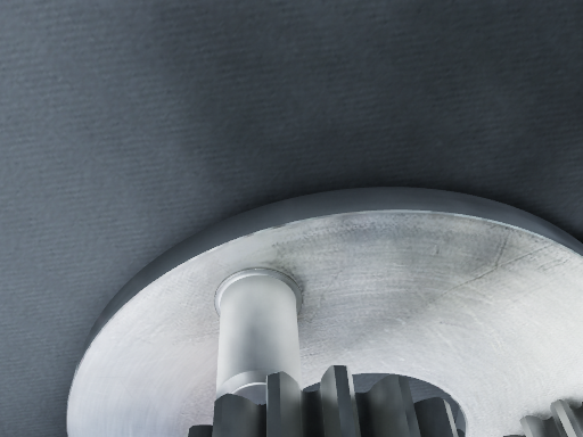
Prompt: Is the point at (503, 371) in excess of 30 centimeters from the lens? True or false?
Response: False

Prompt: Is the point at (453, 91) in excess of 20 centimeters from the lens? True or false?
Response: False

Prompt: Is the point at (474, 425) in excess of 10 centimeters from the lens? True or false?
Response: True

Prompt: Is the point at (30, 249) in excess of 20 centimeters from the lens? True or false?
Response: False

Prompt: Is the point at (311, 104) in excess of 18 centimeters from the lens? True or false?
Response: False

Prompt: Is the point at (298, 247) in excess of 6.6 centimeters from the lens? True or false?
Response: True

